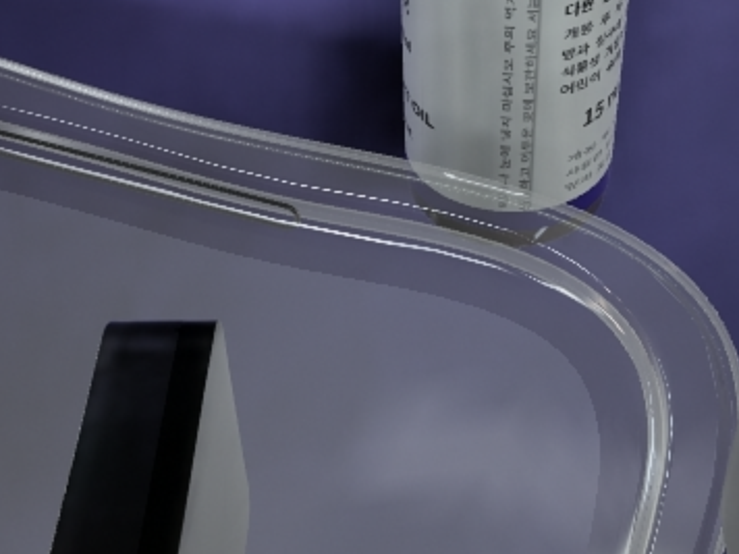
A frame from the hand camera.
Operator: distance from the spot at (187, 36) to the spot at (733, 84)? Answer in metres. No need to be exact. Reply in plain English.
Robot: Straight-line distance, the spot at (187, 36) to the spot at (733, 84): 0.07 m.
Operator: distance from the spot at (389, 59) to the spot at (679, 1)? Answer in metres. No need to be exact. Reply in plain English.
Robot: Straight-line distance, the spot at (389, 59) to the spot at (679, 1): 0.04 m.
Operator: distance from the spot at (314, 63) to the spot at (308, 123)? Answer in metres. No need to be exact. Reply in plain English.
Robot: Straight-line distance, the spot at (314, 63) to the spot at (308, 123): 0.01 m.
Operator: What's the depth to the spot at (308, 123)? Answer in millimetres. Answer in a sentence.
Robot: The spot at (308, 123) appears at a camera distance of 178 mm.
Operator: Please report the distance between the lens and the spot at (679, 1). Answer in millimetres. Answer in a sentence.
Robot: In camera coordinates, the spot at (679, 1) has a depth of 162 mm.
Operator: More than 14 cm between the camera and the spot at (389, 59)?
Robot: Yes.
